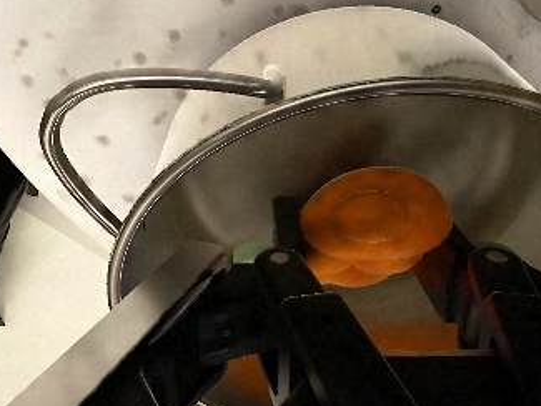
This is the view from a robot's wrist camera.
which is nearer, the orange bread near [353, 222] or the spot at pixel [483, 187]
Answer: orange bread near [353, 222]
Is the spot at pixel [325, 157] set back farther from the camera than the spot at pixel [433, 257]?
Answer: Yes.
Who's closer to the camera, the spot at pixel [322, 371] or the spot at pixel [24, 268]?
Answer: spot at pixel [322, 371]
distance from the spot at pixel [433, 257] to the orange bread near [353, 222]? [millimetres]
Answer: 38
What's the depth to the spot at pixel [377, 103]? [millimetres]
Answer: 167
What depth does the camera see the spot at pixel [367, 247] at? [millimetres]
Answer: 134
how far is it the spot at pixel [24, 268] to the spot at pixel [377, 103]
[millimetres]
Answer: 1037
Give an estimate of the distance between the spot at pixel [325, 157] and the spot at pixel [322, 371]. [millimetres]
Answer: 104
